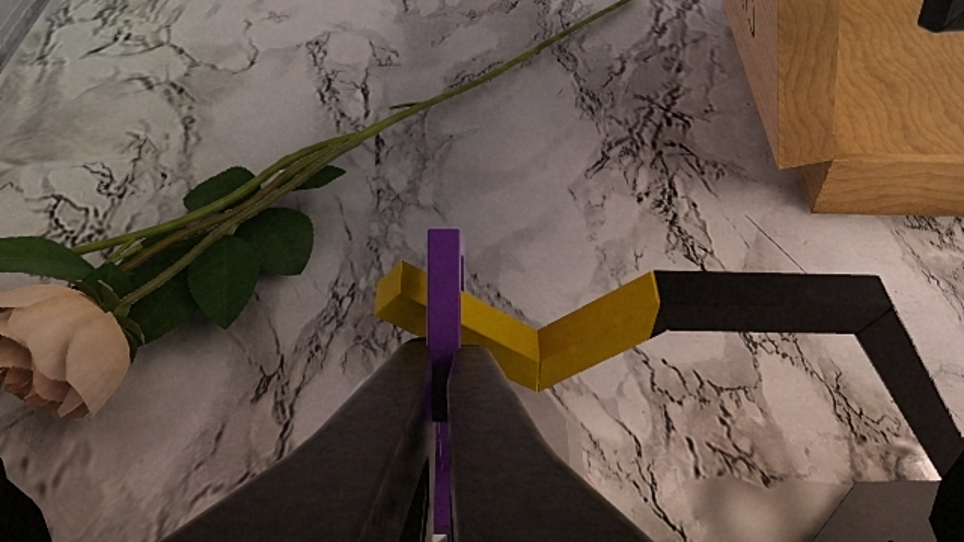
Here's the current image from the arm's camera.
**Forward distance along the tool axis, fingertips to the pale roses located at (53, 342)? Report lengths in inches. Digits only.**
5.8

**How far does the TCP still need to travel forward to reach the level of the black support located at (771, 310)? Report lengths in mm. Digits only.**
6

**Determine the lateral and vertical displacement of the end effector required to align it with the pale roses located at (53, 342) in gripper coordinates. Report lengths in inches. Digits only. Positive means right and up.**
-5.6, -4.0

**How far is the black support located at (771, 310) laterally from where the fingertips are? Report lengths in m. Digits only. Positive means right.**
0.042

